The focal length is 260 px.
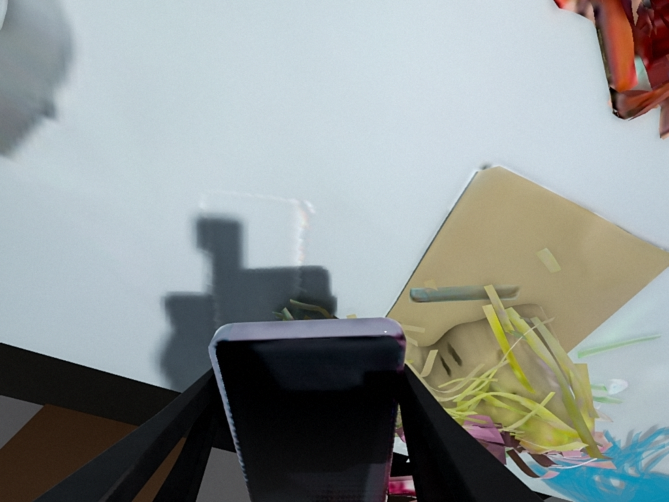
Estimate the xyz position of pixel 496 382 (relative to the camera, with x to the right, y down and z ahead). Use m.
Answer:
(0.125, 0.101, 0.201)

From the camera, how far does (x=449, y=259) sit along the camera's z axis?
197mm

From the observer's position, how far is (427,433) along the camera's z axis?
8.5 centimetres

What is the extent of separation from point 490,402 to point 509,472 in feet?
0.578

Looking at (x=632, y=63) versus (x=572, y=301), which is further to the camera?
(x=572, y=301)

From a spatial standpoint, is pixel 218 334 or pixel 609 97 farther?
pixel 609 97

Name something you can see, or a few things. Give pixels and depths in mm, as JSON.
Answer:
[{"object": "black phone", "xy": [343, 380], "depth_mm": 110}, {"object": "blue fringed sheet", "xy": [652, 488], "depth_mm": 355}, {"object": "grey strip", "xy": [475, 290], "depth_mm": 208}, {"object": "brown paper sheet", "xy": [583, 288], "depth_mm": 206}]

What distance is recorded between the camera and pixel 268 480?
150 mm

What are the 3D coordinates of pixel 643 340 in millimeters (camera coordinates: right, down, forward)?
(270, 78, 228)

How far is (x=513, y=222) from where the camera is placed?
18.1 cm

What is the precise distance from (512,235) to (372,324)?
14.7 cm

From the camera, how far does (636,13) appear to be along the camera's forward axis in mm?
130

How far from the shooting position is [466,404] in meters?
0.208

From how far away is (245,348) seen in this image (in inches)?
3.98

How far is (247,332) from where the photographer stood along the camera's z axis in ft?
0.326

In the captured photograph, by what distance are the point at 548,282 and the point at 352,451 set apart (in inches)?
7.47

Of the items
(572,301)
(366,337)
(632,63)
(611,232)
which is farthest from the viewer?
(572,301)

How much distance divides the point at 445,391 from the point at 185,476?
0.181 meters
